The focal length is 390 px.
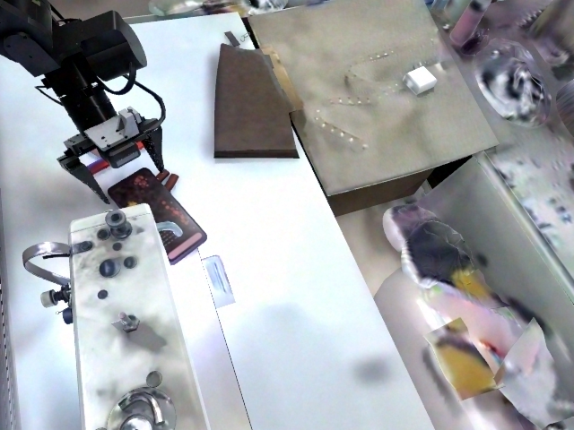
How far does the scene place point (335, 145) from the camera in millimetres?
757

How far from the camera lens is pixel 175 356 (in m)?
0.333

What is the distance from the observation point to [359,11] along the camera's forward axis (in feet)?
3.151

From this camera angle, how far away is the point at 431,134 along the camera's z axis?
806mm

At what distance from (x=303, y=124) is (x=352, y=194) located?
18.4cm

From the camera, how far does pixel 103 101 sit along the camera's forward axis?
53.5 cm

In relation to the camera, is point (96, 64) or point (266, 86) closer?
point (96, 64)

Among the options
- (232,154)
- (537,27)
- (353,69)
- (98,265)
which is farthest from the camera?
(537,27)

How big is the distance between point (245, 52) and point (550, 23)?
769 millimetres

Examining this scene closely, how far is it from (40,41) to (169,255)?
1.034 ft

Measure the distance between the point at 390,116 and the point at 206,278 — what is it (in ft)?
1.627

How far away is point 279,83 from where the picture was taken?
0.812 metres

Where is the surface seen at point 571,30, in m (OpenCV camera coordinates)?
(0.670, -0.434, 0.928)

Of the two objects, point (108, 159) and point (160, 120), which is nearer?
point (108, 159)

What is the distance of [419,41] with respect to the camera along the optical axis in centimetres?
93.6

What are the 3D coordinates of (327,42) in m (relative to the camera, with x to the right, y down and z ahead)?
(0.092, -0.390, 0.890)

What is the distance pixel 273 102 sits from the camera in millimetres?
754

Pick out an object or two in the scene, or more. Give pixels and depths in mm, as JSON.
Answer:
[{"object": "small white block", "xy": [418, 78], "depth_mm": 840}]
